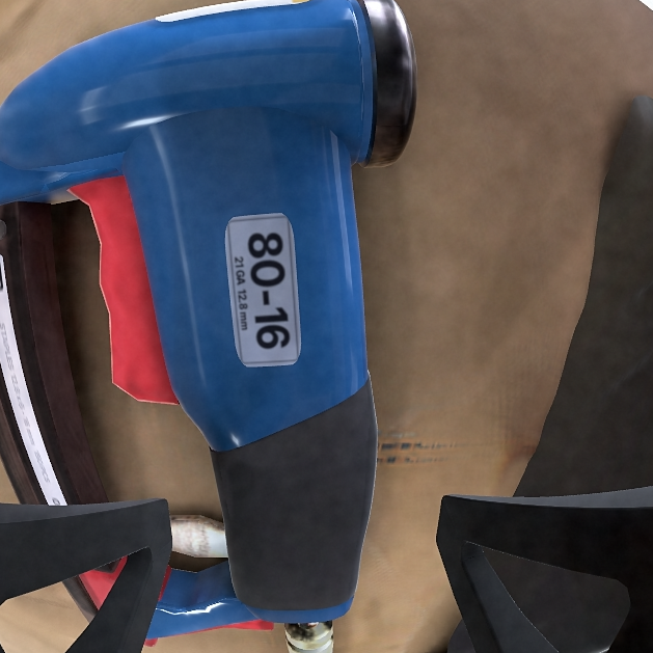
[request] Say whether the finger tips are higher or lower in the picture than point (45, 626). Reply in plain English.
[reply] The finger tips are higher in the picture.
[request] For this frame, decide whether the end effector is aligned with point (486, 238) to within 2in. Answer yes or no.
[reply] no
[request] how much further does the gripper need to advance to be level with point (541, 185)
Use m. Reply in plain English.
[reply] The forward offset of point (541, 185) from the gripper's fingertips along the gripper's axis is 0.016m.
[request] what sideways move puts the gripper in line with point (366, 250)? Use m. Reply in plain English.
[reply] The off-center distance of point (366, 250) from the gripper centerline is 0.017m right.
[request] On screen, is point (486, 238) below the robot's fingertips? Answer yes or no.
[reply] No.
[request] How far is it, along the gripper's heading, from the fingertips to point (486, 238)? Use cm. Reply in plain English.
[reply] The axial distance from the jaws to point (486, 238) is 1.9cm.
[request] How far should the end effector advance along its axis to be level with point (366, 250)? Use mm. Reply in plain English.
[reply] The forward distance from the fingertips along the gripper's axis to point (366, 250) is 20mm.
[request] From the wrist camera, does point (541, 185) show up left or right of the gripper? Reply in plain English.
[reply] Measured against the claw, point (541, 185) lies right.
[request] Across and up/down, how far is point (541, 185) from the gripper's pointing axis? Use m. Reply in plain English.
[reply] To center point (541, 185) on the tool axis, the gripper moves 0.077m right and 0.093m up.
